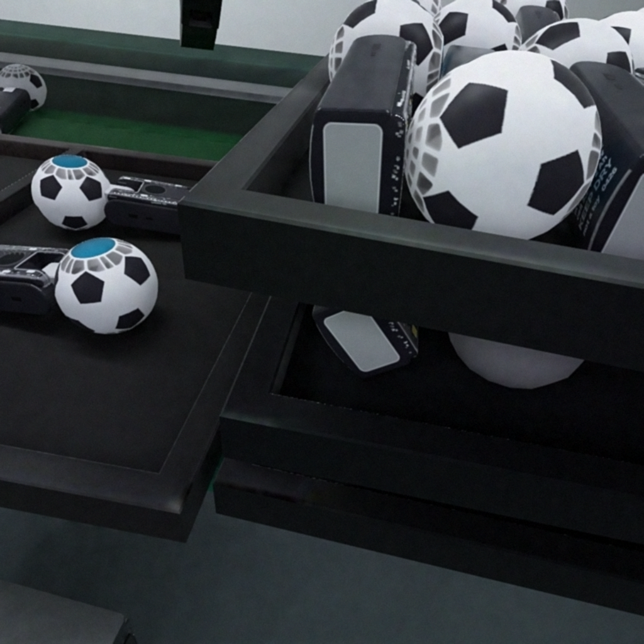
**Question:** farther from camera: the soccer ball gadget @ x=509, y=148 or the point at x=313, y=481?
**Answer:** The point at x=313, y=481 is further.

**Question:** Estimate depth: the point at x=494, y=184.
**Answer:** That's 155 millimeters.

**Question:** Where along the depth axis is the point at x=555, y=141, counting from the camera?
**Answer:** Close to 149 millimeters.

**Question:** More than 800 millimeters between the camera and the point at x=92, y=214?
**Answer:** No.

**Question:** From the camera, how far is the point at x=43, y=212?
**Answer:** The depth is 439 millimeters.

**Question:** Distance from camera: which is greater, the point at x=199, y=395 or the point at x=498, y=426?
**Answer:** The point at x=199, y=395, it's more distant.

